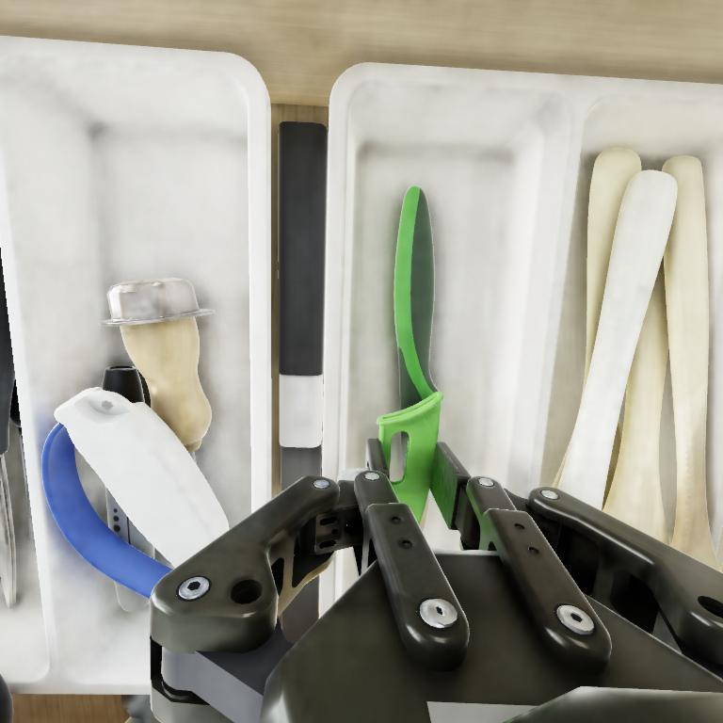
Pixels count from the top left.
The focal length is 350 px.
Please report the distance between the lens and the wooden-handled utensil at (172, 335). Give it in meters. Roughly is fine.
0.16 meters.
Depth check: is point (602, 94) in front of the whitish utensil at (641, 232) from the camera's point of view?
Yes.
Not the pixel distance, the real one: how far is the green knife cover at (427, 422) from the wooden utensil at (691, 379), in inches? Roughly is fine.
5 inches.
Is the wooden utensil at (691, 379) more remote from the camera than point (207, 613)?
Yes.
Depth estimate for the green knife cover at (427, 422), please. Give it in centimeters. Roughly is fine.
16 centimeters.
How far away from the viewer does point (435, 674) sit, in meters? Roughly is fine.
0.06 meters.
